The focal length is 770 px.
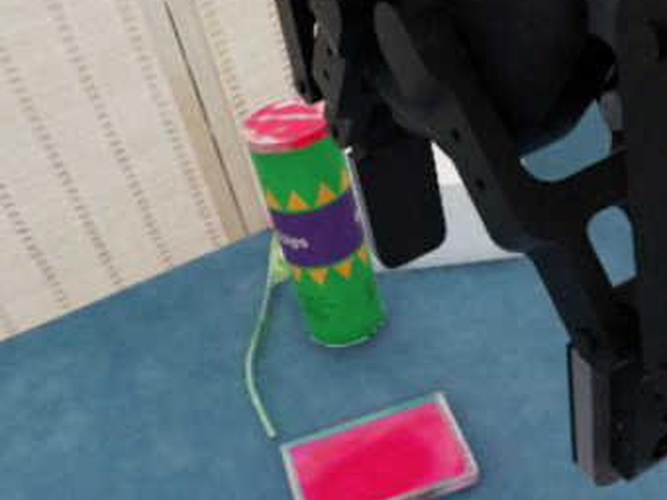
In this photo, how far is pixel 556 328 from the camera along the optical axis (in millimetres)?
627

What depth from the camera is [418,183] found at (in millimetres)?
212

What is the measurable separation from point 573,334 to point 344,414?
19.48 inches

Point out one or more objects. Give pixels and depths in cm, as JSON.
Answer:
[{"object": "artificial flower", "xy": [275, 263], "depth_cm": 78.6}, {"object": "red flat case", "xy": [350, 453], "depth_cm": 55.7}, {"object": "green chips can", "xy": [297, 179], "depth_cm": 57.3}]

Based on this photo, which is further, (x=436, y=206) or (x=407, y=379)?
(x=407, y=379)

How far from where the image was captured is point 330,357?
0.66m

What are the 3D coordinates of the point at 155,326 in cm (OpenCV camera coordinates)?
(-17.6, 7.7, 75.9)

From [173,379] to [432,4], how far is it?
1.995ft

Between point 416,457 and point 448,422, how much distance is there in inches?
1.52

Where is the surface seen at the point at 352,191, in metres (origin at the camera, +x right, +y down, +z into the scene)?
(0.015, -0.045, 0.610)

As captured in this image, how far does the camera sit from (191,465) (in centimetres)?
59.6

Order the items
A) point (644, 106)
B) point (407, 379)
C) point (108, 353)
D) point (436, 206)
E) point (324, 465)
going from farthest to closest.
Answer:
1. point (108, 353)
2. point (407, 379)
3. point (324, 465)
4. point (436, 206)
5. point (644, 106)

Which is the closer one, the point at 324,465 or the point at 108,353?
the point at 324,465

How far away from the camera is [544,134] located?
12.9 cm

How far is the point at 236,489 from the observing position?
1.855 feet

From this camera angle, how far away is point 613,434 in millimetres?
140

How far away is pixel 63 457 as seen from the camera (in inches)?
25.06

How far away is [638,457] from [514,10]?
8.2 centimetres
